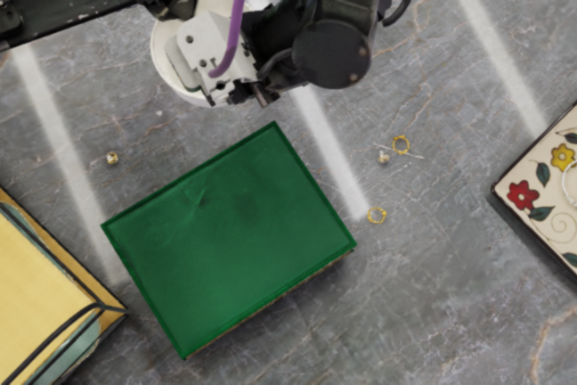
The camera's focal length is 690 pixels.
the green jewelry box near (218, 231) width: 23 centimeters
